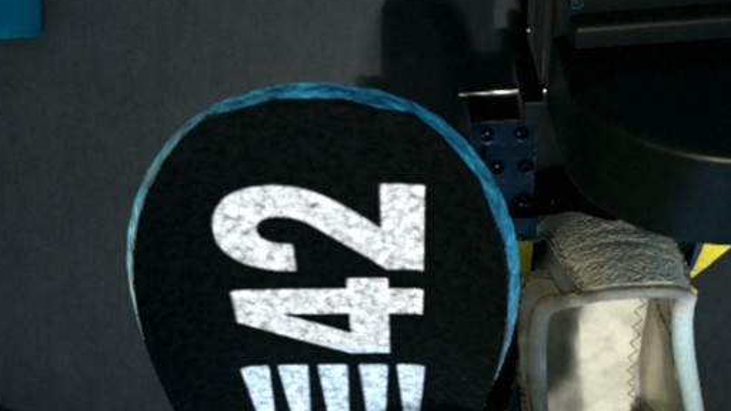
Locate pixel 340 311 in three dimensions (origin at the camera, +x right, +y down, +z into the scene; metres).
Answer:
(-0.004, 0.016, 0.095)

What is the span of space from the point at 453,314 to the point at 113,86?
32.5 centimetres

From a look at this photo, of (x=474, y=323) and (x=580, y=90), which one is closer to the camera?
(x=474, y=323)

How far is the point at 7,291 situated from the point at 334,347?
392mm

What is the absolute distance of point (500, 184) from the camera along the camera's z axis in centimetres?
25.0

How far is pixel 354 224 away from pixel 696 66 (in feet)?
0.406

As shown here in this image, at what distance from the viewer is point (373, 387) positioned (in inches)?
4.23

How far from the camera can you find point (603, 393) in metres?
0.351

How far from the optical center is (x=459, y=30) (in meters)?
0.323

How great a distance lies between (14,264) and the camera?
1.337ft

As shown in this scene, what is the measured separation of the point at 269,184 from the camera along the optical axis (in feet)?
0.263

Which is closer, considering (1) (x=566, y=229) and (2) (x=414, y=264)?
(2) (x=414, y=264)

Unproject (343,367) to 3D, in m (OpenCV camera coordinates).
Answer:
(-0.004, 0.027, 0.104)

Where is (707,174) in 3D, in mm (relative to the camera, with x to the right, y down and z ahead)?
(78, -7, 135)

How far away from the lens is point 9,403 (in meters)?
0.443

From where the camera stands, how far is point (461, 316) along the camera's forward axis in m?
0.091

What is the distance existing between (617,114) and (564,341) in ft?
0.731

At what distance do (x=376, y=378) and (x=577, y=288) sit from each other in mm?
158

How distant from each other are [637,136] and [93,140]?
0.327 metres

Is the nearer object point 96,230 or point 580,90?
point 580,90

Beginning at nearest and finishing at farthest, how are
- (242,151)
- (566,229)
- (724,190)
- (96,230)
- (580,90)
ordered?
(242,151) < (724,190) < (580,90) < (566,229) < (96,230)

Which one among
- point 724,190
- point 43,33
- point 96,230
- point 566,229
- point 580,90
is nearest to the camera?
point 724,190

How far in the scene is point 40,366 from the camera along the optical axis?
0.430 metres
